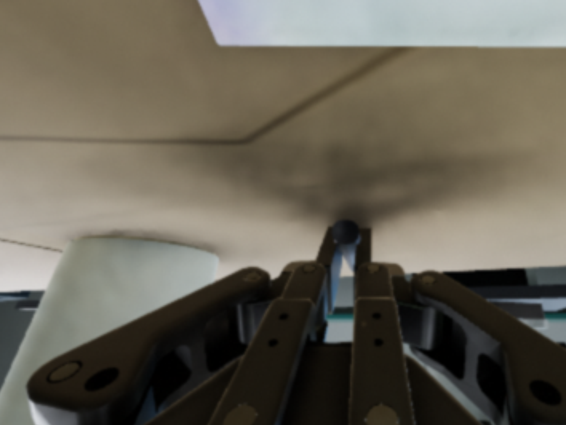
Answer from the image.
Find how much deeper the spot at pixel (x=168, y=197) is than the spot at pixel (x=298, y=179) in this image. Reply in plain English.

Subtracting the depth of the spot at pixel (x=298, y=179) from that of the spot at pixel (x=168, y=197) gives 3.0 cm.

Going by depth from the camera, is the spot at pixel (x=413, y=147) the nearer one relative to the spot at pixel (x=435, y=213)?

Yep.

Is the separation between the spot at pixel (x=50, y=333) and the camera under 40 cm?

Yep.

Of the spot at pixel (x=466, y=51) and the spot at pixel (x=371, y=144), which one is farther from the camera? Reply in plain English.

For the spot at pixel (x=371, y=144) versus the spot at pixel (x=466, y=51), the deeper object is the spot at pixel (x=371, y=144).

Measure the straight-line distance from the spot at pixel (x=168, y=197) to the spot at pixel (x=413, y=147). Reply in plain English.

The distance of the spot at pixel (x=168, y=197) from the spot at pixel (x=413, y=147) is about 9.7 cm.

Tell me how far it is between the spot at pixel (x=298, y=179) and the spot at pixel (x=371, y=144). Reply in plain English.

The straight-line distance between the spot at pixel (x=298, y=179) and the spot at pixel (x=371, y=144) is 3.4 cm.

